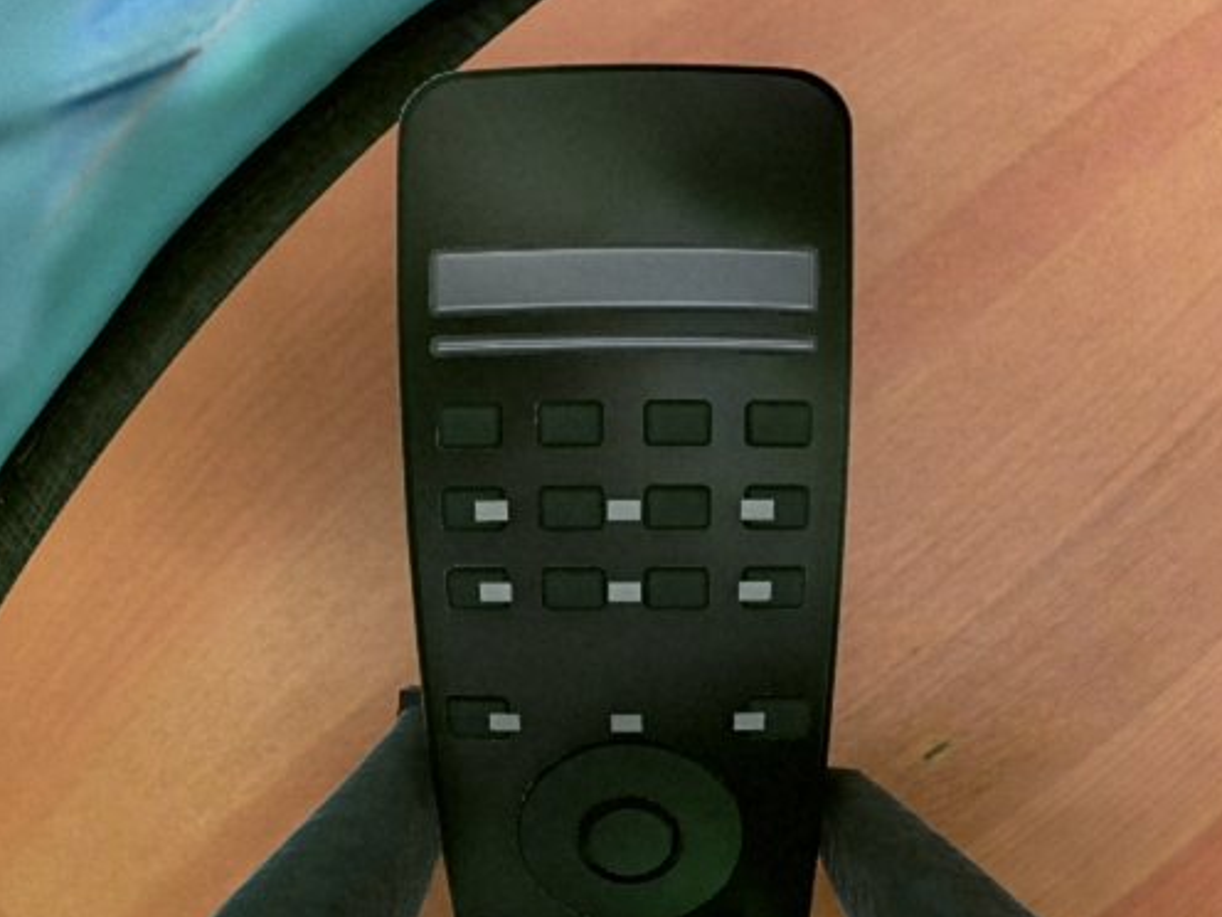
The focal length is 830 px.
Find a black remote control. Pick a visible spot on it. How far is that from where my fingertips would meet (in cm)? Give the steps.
Where the fingertips would meet: pixel (632, 801), depth ≈ 9.8 cm
Black remote control: pixel (629, 718), depth ≈ 8.0 cm
Forward = object depth - fingertip depth = 8.0 - 9.8 = -1.8 cm
Right of the fingertips ≈ 0.0 cm
Down from the fingertips ≈ -1.4 cm
Distance = √(forward² + right² + down²) = √((-1.8)² + 0.0² + (-1.4)²) = 2.3 cm
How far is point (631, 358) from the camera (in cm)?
7.3
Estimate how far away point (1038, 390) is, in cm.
13.2
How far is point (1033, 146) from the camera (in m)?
0.121
